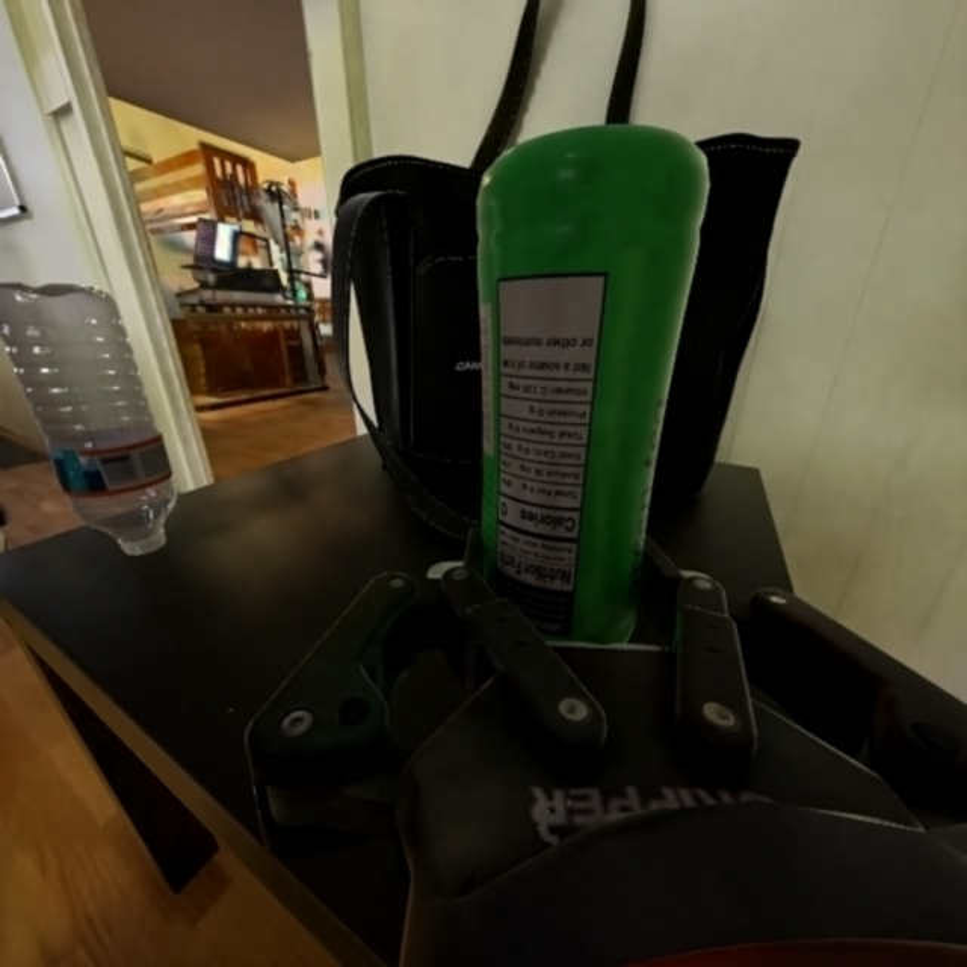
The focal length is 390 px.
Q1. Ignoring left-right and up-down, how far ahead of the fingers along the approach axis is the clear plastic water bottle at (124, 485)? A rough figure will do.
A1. about 10 cm

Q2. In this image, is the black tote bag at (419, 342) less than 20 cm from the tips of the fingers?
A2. nope

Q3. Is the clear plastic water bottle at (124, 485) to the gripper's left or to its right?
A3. left

